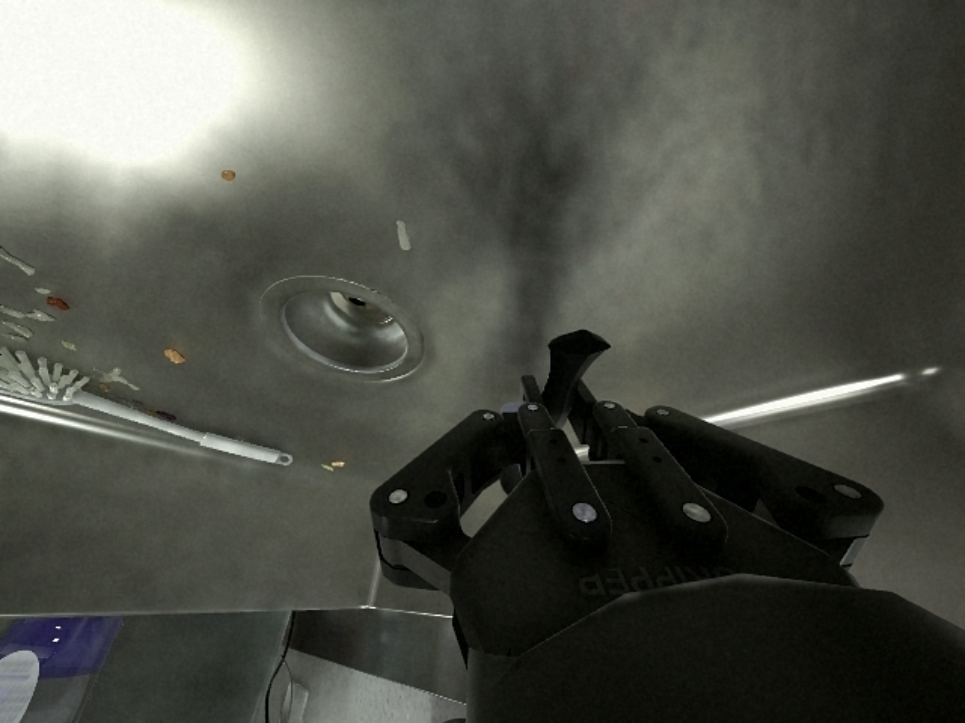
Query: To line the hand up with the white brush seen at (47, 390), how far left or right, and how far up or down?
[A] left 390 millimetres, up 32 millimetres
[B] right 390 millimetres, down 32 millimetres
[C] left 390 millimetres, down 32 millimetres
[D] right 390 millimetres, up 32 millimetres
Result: C
